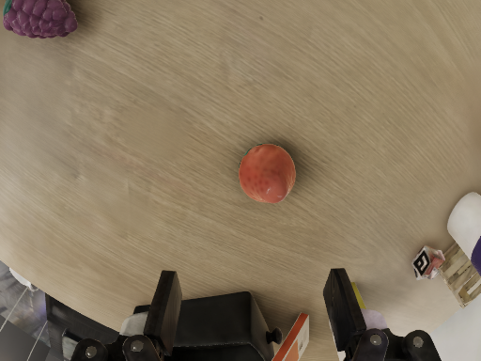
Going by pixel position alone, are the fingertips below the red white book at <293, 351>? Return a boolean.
False
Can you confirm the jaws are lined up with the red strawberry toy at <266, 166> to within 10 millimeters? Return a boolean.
False
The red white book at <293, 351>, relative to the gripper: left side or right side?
Right
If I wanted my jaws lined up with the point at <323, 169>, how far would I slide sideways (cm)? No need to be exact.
Right 6 centimeters
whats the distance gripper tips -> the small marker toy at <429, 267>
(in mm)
263 millimeters
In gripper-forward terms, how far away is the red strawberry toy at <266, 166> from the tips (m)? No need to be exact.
0.06 meters
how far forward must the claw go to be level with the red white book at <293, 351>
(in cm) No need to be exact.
5 centimeters
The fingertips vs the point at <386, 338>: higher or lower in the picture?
Higher
